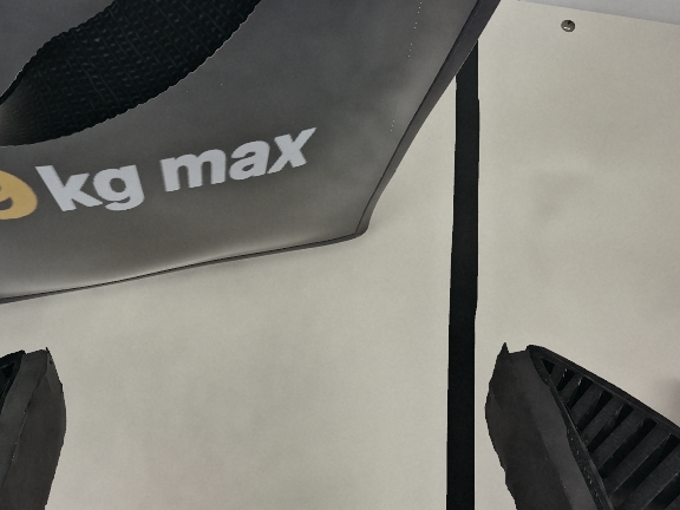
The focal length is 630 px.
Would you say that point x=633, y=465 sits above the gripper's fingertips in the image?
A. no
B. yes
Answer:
A. no
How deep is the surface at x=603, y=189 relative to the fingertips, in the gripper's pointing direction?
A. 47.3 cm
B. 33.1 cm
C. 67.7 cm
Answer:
B. 33.1 cm
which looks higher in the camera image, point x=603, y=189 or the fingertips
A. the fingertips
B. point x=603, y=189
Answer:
B. point x=603, y=189
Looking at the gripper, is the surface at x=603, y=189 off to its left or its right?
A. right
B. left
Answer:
A. right
